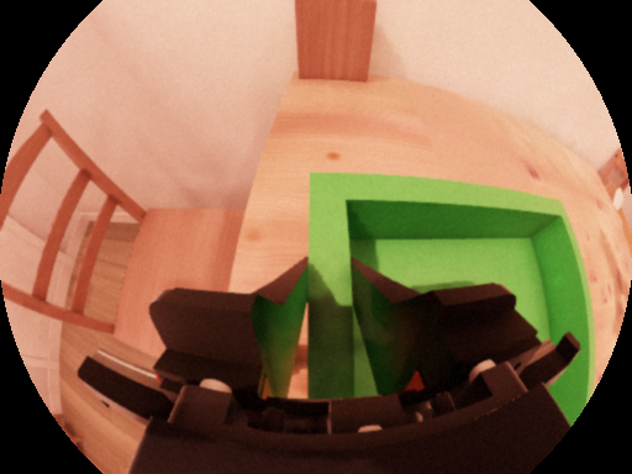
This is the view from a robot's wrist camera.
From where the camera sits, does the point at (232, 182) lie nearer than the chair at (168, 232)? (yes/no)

No

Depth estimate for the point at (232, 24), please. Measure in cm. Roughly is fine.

26 centimetres

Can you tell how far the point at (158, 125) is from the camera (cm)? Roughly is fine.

47 centimetres

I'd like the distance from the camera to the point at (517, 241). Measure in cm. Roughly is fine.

18 centimetres

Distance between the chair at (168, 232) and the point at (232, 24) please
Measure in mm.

553 millimetres

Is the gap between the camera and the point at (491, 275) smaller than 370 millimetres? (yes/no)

Yes

